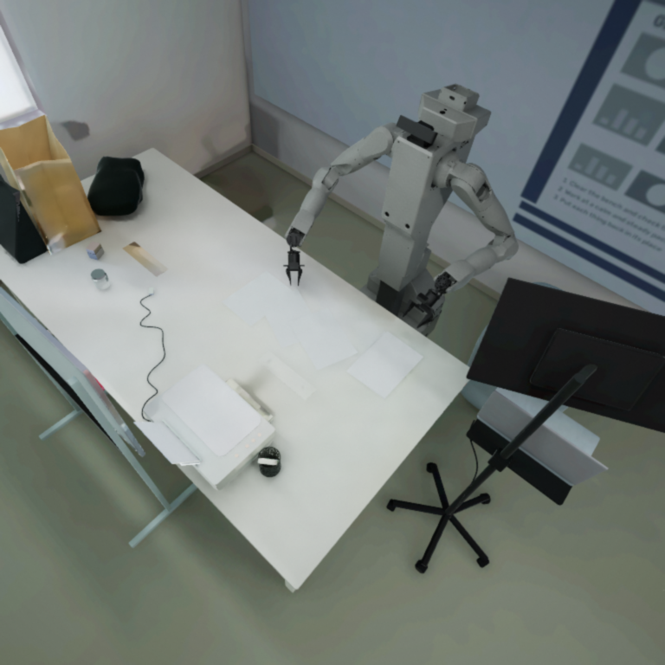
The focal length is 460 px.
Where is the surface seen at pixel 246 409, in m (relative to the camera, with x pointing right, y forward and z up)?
(-0.328, 1.766, -0.295)

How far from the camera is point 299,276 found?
2.24 metres

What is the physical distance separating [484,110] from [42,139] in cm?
209.9

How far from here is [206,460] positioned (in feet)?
5.39

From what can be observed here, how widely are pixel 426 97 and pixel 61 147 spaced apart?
1.69 m

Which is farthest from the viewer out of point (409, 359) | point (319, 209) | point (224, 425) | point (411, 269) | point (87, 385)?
point (411, 269)

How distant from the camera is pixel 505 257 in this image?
2162mm

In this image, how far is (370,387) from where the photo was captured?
203.3 cm

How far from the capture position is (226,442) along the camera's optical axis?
1.69 m

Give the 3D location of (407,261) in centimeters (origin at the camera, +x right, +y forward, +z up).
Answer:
(38.7, 239.8, 36.5)

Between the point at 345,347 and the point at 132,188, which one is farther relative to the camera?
the point at 132,188

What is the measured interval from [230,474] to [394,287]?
1.40 m

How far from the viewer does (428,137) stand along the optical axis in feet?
5.84

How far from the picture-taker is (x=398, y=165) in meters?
1.99

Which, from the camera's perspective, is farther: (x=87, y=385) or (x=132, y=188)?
(x=132, y=188)

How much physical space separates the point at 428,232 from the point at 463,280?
434mm

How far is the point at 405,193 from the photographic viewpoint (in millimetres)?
2056
